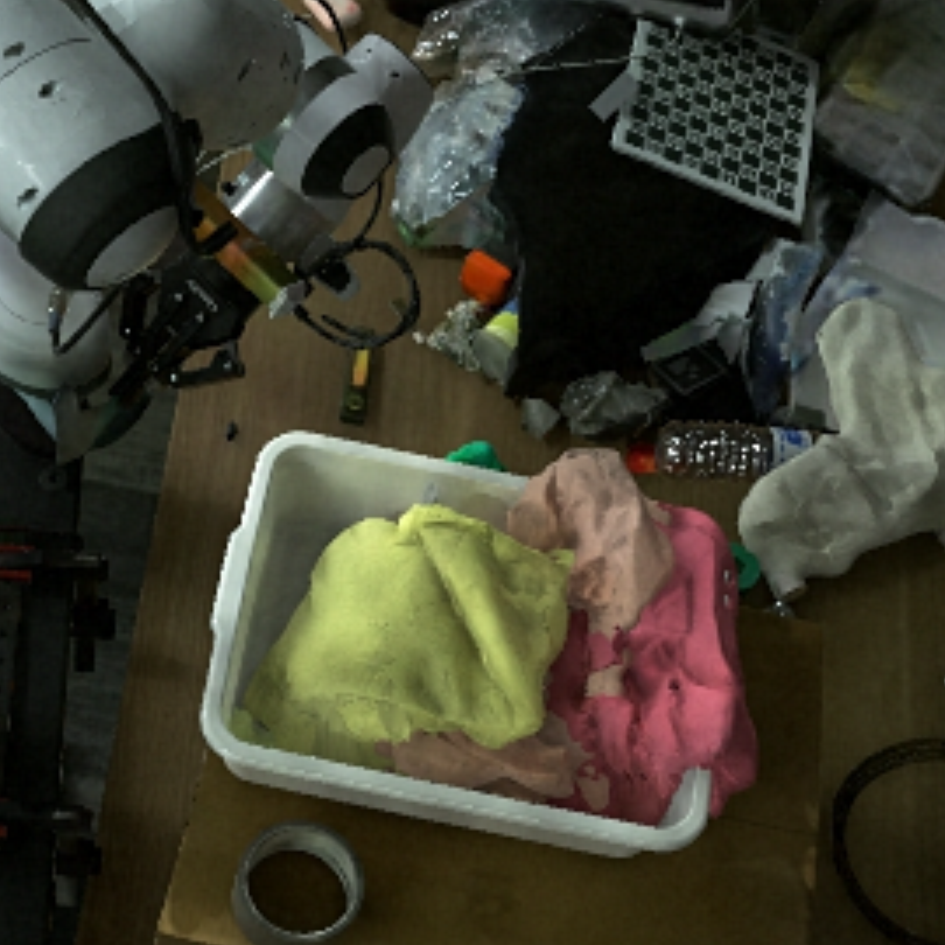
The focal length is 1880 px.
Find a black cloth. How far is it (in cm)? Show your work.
Pixel: (607, 288)
Endpoints: (511, 126), (661, 337)
Apparent span = sqrt((661 - 511)^2 + (337 - 126)^2) = 259 px
Actual span ≈ 25.8 cm
Distance = focal length * actual span / apparent span = 1880 * 25.8 / 259 = 187.3 cm
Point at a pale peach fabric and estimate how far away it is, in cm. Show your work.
Pixel: (593, 495)
Endpoints: (543, 472), (650, 601)
Apparent span = sqrt((650 - 543)^2 + (601 - 472)^2) = 168 px
Actual span ≈ 12.3 cm
Distance = focal length * actual span / apparent span = 1880 * 12.3 / 168 = 137.6 cm
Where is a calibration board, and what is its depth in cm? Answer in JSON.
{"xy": [715, 120], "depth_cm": 188.3}
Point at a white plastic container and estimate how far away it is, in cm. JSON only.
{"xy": [323, 502], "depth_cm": 144.4}
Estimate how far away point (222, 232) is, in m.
1.07
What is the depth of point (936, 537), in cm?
183.7
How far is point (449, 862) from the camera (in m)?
1.36
